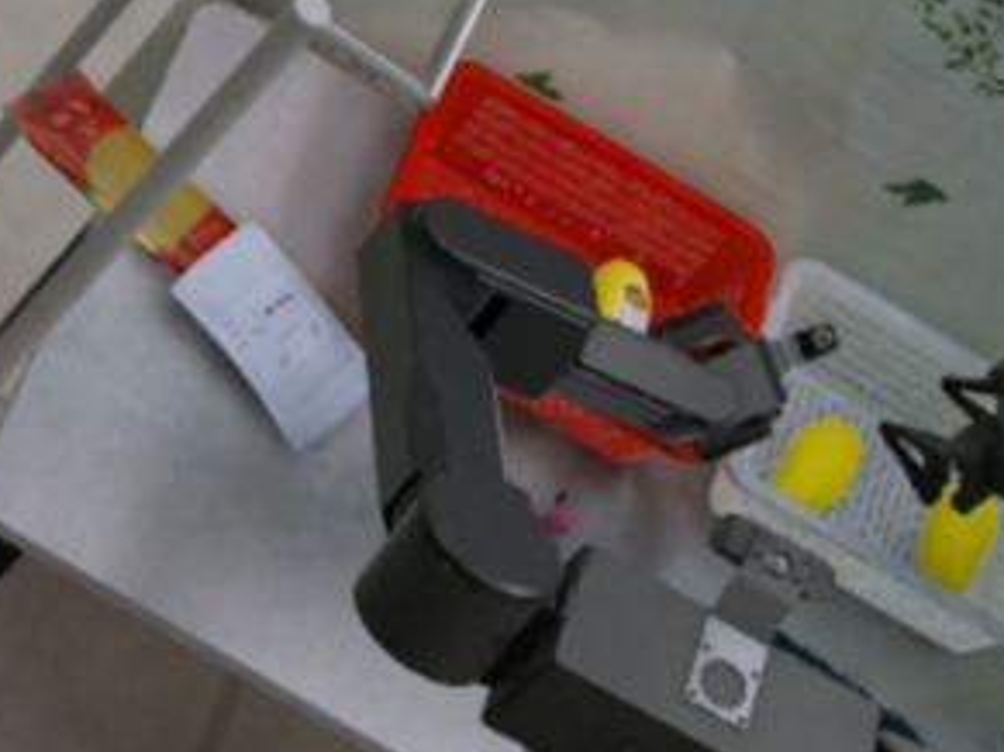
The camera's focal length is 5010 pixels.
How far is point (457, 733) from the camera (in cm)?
417.8
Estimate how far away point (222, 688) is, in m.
5.00
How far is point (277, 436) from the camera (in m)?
4.24
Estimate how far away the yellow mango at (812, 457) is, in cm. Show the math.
Actual size ≈ 6.4 cm
Opposite edges: (787, 445), (852, 477)
Apparent size = √((852 - 787)² + (477 - 445)²) = 72 px
Depth = focal length · actual size / apparent size = 5010 · 6.4 / 72 = 445.3 cm
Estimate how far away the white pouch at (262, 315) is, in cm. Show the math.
Actual size ≈ 18.1 cm
Opposite edges: (210, 249), (341, 417)
Apparent size = √((341 - 210)² + (417 - 249)²) = 213 px
Depth = focal length · actual size / apparent size = 5010 · 18.1 / 213 = 425.7 cm
